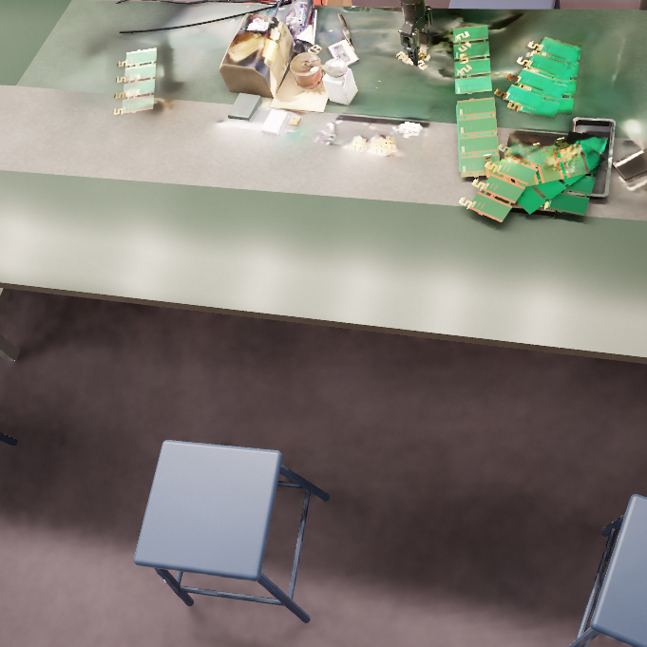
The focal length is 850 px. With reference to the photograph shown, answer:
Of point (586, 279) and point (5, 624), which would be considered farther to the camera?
point (5, 624)

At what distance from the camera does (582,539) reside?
2140 millimetres

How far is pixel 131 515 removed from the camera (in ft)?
7.872

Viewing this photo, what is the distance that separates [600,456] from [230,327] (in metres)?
1.136

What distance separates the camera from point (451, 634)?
2.098m

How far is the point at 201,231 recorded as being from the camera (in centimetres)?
187.2

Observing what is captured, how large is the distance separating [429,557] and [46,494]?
112.1 cm

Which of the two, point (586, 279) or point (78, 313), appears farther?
point (78, 313)

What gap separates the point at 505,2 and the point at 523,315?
1.166m

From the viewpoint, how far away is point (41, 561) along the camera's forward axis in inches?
94.02

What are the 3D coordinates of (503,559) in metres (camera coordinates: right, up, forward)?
(0.456, -0.599, 2.155)

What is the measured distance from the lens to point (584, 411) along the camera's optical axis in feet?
7.501

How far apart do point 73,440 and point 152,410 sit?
0.251m

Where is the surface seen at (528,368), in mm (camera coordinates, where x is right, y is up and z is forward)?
(572, -125, 2373)

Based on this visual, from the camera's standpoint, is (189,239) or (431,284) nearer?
(431,284)

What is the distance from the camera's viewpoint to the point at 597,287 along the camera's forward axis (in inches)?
64.35

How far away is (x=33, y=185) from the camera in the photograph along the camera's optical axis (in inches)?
79.69
